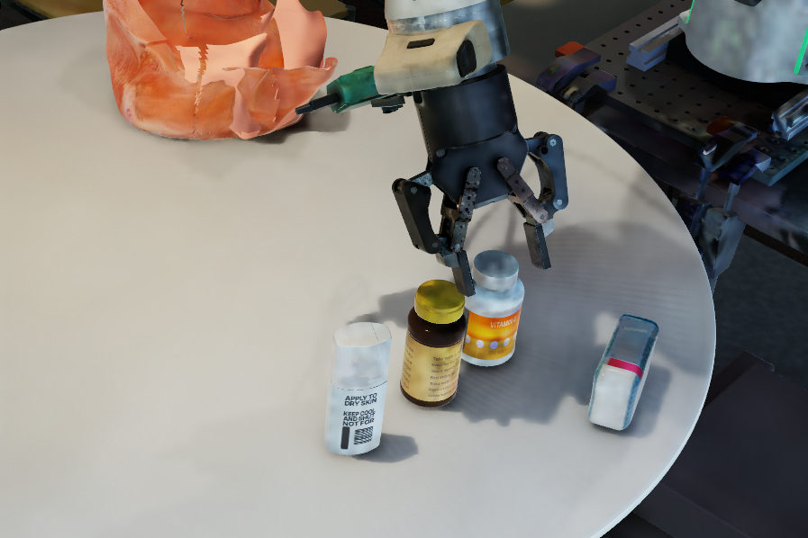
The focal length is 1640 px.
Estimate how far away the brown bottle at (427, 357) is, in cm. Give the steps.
True size ≈ 4.8 cm
Edge pixels: (403, 354), (460, 362)
Apparent size = √((460 - 403)² + (362 - 354)²) = 58 px
Depth = focal length · true size / apparent size = 1640 · 4.8 / 58 = 135.7 cm
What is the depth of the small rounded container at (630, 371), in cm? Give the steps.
True size ≈ 10.5 cm
Edge pixels: (603, 426), (640, 316)
Apparent size = √((640 - 603)² + (426 - 316)²) = 116 px
Depth = focal length · true size / apparent size = 1640 · 10.5 / 116 = 148.4 cm
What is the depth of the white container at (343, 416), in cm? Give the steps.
True size ≈ 4.6 cm
Edge pixels: (326, 414), (382, 419)
Apparent size = √((382 - 326)² + (419 - 414)²) = 56 px
Depth = focal length · true size / apparent size = 1640 · 4.6 / 56 = 134.7 cm
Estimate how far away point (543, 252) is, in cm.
131.4
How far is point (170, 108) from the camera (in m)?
1.64
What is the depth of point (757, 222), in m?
1.76
